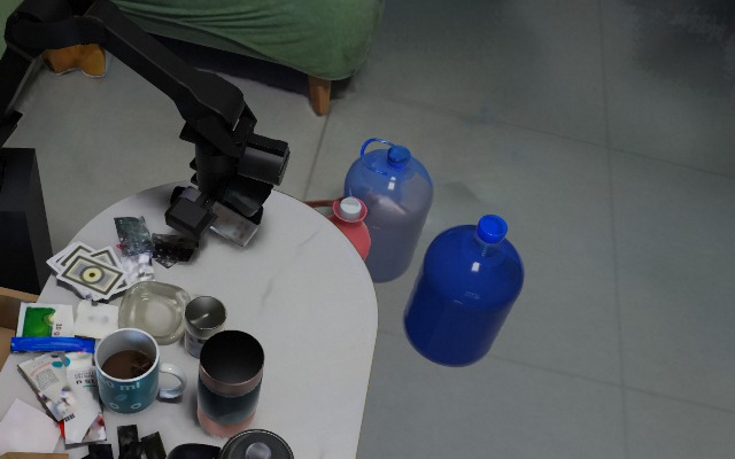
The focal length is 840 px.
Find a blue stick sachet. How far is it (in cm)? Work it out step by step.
Position in the image: (69, 345)
Endpoints: (10, 343), (95, 344)
Size in the image = sqrt((95 - 10)^2 + (344 - 343)^2) = 85 px
True size ≈ 11.1 cm
Depth = focal length * true size / size in the image = 840 * 11.1 / 85 = 109.7 cm
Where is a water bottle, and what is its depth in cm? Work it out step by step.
Position in the image: (482, 269)
Endpoints: (420, 265), (509, 313)
Size in the image = sqrt((509 - 420)^2 + (313 - 265)^2) = 101 px
True size ≈ 20.5 cm
Depth = focal length * true size / size in the image = 840 * 20.5 / 101 = 170.5 cm
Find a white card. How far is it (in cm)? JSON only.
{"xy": [44, 436], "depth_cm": 108.5}
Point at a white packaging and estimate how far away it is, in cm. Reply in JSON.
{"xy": [53, 391], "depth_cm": 110.8}
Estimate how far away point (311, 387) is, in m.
1.207
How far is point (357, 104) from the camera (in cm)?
233.0
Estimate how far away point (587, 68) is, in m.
2.635
